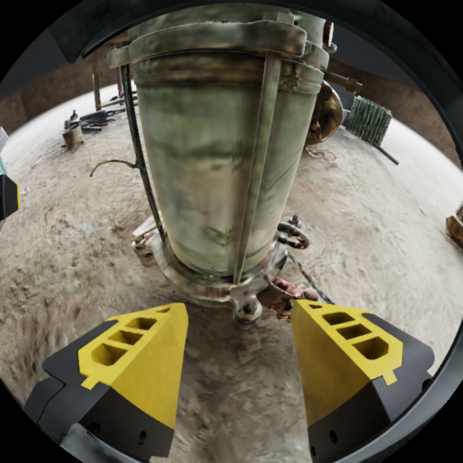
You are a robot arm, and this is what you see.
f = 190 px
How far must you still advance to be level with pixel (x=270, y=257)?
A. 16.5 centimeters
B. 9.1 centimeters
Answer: B.
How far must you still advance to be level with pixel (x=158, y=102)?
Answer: 1.1 centimeters
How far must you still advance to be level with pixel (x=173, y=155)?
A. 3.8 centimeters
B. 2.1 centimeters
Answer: B.
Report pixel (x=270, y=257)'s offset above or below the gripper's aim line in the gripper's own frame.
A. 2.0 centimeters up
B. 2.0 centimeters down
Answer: B.
